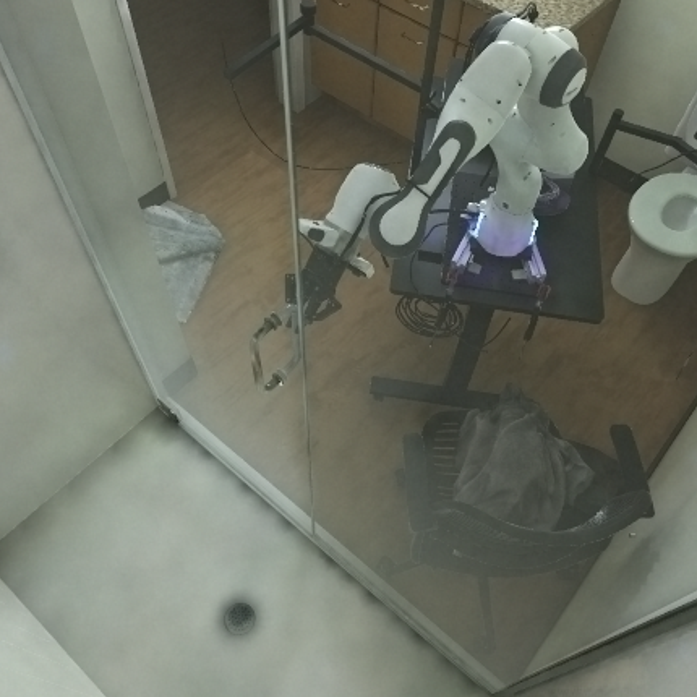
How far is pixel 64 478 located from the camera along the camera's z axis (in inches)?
86.56

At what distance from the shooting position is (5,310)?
1620 mm

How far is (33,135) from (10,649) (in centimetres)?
113.5

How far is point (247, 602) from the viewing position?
6.595 feet

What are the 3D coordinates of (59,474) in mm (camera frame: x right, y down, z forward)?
(-982, 431, 2162)

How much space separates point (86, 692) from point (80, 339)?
3.203ft

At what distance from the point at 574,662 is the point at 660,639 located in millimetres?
375

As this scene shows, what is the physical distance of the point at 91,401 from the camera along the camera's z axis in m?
2.084

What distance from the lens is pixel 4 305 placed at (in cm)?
160.8

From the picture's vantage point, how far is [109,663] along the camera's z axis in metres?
1.897

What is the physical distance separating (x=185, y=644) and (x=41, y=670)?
1.754 ft

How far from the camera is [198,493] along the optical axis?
2.214m

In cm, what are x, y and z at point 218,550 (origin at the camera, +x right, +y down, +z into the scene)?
(-43.5, 67.7, 210.3)

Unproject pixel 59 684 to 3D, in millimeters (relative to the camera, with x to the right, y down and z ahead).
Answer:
(-695, 810, 1497)

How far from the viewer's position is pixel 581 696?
3.645ft

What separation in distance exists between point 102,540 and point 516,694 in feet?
4.517

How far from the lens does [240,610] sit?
1994mm
